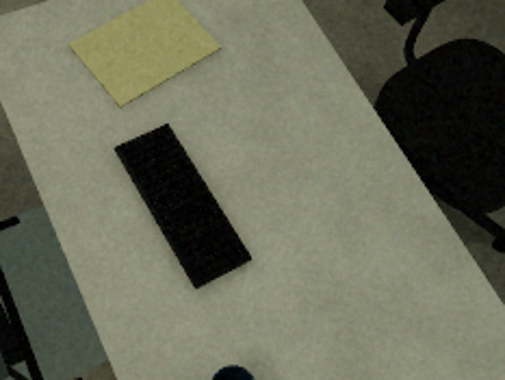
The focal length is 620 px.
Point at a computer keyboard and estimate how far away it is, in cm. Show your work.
Location: (172, 187)
Edge pixels: (156, 219), (207, 189)
Apparent size = √((207 − 156)² + (219 − 189)²) = 59 px
Actual size ≈ 12.3 cm
Depth = focal length × actual size / apparent size = 620 × 12.3 / 59 = 129.3 cm
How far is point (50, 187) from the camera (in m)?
1.275
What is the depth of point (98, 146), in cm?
131.8
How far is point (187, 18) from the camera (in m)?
1.453
